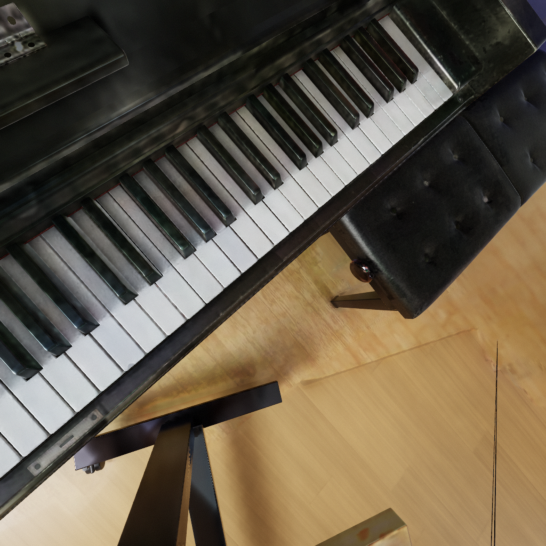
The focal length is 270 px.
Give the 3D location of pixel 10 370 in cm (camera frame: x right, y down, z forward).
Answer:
(-22.1, 8.2, 22.5)

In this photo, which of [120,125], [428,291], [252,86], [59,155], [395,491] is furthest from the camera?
[395,491]

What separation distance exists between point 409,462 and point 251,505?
66.4cm

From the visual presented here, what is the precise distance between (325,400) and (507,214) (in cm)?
86.3

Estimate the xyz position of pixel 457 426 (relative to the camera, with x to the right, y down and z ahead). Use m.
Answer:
(0.823, 0.683, 1.193)

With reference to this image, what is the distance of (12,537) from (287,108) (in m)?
1.328

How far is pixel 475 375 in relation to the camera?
49.14 inches

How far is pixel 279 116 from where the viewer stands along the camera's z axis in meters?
0.318

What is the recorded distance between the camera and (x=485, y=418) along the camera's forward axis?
1234 mm

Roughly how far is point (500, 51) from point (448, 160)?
374 mm

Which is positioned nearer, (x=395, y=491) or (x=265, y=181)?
(x=265, y=181)

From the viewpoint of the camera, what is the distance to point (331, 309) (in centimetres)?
111.2

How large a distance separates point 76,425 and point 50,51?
0.287 m

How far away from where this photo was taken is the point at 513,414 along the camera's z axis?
1.275 meters

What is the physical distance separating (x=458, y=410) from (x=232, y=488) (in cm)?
102.0

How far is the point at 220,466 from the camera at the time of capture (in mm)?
941

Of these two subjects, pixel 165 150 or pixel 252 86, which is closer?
pixel 165 150

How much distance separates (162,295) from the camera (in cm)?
26.0

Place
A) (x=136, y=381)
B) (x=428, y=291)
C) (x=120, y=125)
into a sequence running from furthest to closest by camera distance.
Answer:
(x=428, y=291) → (x=136, y=381) → (x=120, y=125)

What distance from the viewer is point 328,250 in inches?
44.85

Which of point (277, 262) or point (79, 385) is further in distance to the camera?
point (277, 262)

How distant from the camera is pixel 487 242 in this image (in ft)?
2.385

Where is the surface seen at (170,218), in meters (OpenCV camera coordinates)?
(-0.104, -0.056, 0.272)
